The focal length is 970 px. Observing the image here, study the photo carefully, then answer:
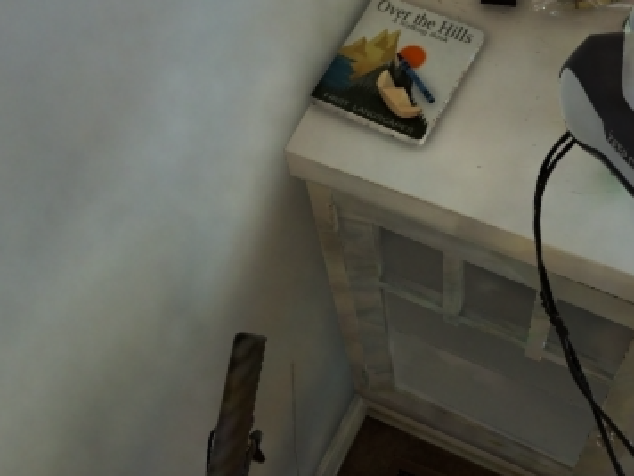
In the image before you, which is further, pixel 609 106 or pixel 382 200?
pixel 382 200

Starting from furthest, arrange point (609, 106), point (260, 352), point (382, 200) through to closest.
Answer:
point (382, 200) → point (260, 352) → point (609, 106)

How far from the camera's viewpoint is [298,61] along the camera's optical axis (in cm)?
117.2

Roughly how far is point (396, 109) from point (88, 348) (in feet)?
1.602

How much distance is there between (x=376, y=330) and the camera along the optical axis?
1.720 meters

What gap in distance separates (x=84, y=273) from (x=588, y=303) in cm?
66.4

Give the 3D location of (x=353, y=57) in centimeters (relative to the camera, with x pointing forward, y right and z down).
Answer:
(126.1, 4.7, -23.1)

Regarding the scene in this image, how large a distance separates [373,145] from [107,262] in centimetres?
42.2

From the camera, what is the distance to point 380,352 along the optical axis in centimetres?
180.8

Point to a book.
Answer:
[390, 29]

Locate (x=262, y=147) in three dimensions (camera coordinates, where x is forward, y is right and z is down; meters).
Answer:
(1.166, -0.065, -0.108)

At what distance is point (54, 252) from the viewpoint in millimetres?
832

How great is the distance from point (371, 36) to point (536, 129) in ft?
0.812

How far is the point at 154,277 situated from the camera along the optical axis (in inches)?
40.30

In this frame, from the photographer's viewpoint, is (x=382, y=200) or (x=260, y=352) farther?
(x=382, y=200)

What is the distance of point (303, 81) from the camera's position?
120.9cm

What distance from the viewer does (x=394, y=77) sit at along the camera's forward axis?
4.070 ft

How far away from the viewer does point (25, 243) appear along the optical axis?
2.586ft
